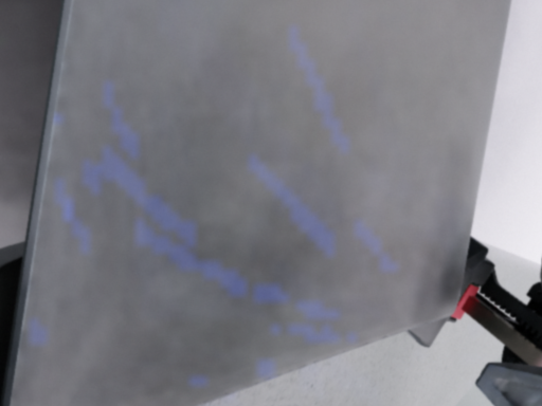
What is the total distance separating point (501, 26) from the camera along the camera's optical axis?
37.9 cm

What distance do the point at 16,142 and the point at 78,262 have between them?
2.00 inches

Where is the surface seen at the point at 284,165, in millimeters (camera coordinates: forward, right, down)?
(195, 3, -8)

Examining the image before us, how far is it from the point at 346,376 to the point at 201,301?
0.33 metres

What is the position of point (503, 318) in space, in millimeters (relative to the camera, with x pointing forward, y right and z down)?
(431, 116, 58)

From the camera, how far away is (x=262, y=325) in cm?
19.9

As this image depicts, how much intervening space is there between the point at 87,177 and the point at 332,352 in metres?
0.14

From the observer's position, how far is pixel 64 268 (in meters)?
0.13

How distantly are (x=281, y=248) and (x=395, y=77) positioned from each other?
0.08 metres

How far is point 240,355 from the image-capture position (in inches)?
7.54

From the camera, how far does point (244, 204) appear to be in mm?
180

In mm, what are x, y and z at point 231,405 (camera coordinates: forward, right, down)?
(351, -16, 82)

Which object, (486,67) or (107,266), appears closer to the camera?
(107,266)

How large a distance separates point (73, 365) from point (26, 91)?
6.1 centimetres

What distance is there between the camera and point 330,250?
0.23 meters

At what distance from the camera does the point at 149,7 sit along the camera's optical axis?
0.453 ft

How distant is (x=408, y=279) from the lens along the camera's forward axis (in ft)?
1.01

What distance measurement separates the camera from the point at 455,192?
353 millimetres

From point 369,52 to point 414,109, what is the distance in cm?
5.2
